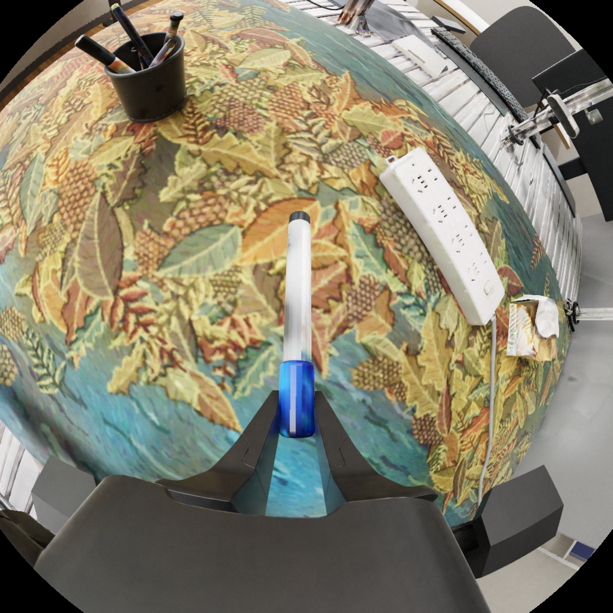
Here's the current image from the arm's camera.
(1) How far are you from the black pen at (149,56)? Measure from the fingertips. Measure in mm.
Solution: approx. 344 millimetres
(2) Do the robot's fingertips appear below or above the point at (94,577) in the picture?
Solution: above
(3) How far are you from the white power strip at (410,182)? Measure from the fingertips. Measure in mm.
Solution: approx. 253 millimetres
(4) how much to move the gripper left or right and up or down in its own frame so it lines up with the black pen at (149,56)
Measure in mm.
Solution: left: 157 millimetres and up: 263 millimetres
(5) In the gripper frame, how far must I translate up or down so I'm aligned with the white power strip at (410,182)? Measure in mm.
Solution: up: 104 millimetres
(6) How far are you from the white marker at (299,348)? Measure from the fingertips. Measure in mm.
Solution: approx. 28 millimetres
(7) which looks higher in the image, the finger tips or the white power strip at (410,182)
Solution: the white power strip at (410,182)
